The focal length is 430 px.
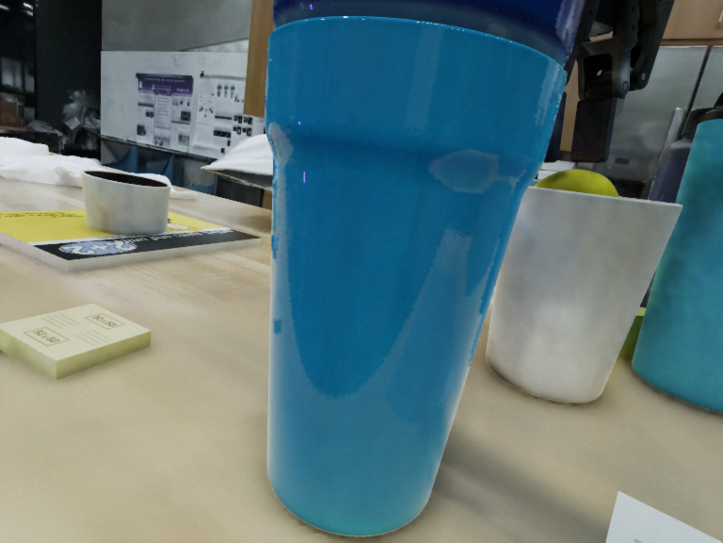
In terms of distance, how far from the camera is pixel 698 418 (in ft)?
0.832

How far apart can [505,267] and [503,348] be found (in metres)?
0.049

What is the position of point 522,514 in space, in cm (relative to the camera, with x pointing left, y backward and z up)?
(-6.0, -15.9, -9.1)

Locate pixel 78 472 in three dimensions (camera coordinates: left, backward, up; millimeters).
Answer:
(99, -148, -70)

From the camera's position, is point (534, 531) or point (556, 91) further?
point (534, 531)

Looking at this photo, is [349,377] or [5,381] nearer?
[349,377]

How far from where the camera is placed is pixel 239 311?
311 mm

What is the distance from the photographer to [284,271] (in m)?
0.124

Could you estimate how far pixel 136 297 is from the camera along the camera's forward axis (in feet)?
1.015

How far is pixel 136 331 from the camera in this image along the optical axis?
236 millimetres

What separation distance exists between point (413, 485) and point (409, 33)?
0.128 m

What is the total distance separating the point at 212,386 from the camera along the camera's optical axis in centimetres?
21.2

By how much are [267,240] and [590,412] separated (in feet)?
1.400

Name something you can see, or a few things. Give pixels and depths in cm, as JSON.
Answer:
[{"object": "yellow book", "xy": [87, 251], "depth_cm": 36.7}, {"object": "tall white cup", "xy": [563, 280], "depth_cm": 22.6}, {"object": "low white cup", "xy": [127, 195], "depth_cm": 42.3}, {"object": "blue plastic tumbler", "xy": [373, 215], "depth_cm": 10.4}]

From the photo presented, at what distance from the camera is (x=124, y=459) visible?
0.157m

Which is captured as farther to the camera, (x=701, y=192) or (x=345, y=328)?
(x=701, y=192)

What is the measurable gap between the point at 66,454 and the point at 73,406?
32 mm

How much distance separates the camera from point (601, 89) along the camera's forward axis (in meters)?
0.258
